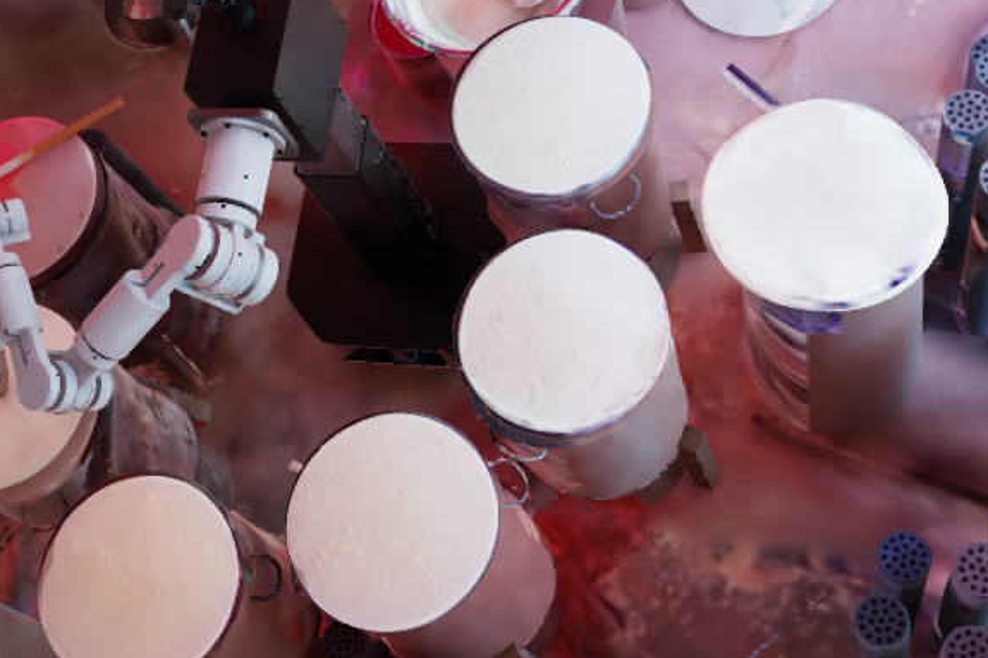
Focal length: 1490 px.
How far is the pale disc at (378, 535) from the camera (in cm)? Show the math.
Actual span ≈ 38.4 cm
Endpoints: (315, 599), (469, 445)
Span in pixels = sqrt((469 - 315)^2 + (599 - 445)^2) = 218 px
Distance = focal length * actual span / span in pixels = 1490 * 38.4 / 218 = 262.5 cm
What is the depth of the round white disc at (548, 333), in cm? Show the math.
Actual span ≈ 38.7 cm
Endpoints: (460, 355), (666, 304)
Span in pixels = sqrt((666 - 460)^2 + (355 - 304)^2) = 212 px
Distance = focal length * actual span / span in pixels = 1490 * 38.7 / 212 = 272.0 cm
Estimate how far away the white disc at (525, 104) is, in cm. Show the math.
Actual span ≈ 38.6 cm
Endpoints: (454, 104), (649, 104)
Span in pixels = 649 - 454 = 195 px
Distance = focal length * actual span / span in pixels = 1490 * 38.6 / 195 = 294.9 cm
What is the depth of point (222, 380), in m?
3.755
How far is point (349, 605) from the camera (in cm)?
261.1
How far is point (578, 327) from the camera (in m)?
2.709
